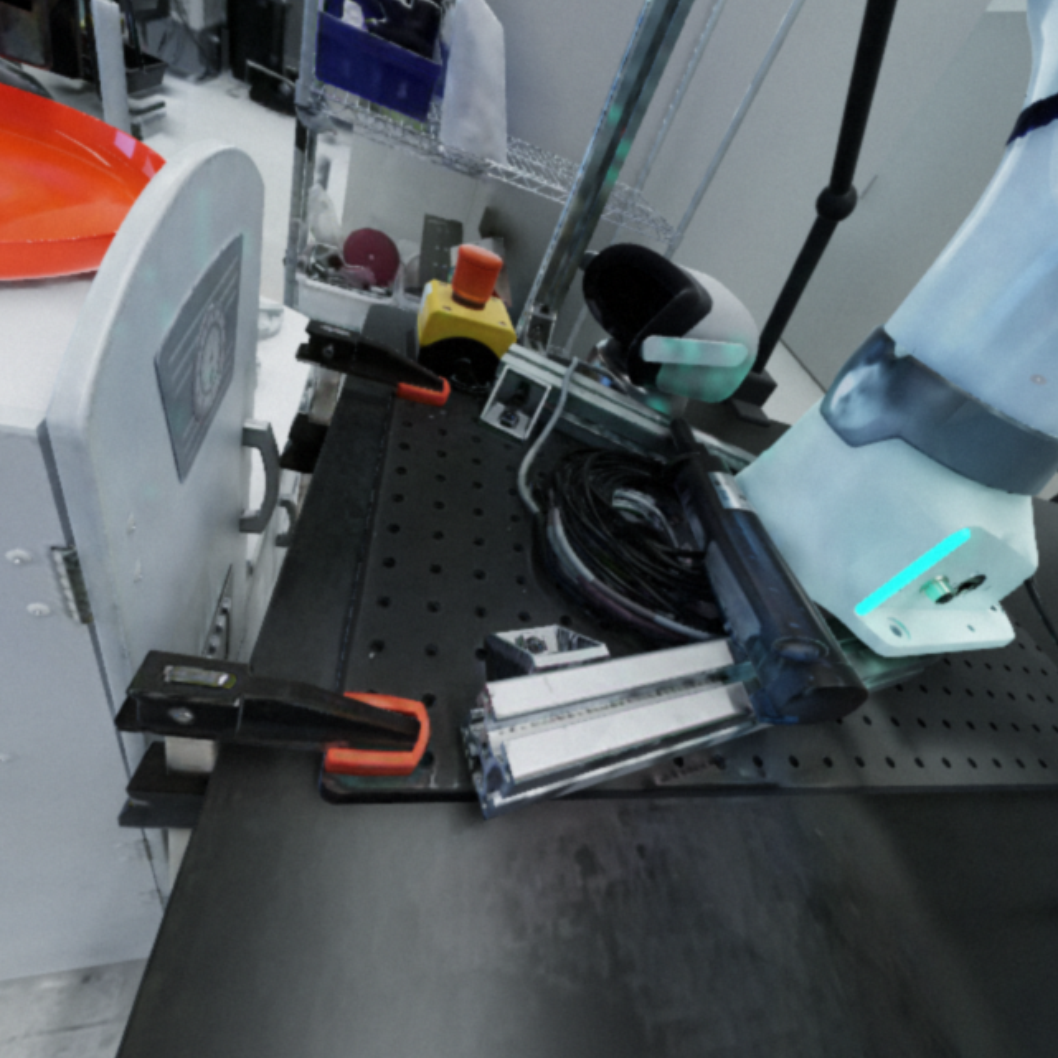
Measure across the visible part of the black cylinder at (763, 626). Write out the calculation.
Physical size ≈ 18.9 cm
Edge pixels: (663, 467), (824, 722)
Apparent size = √((824 - 663)² + (722 - 467)²) = 302 px
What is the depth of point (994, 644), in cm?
36.4
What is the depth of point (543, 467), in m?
0.41
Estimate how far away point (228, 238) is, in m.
0.28
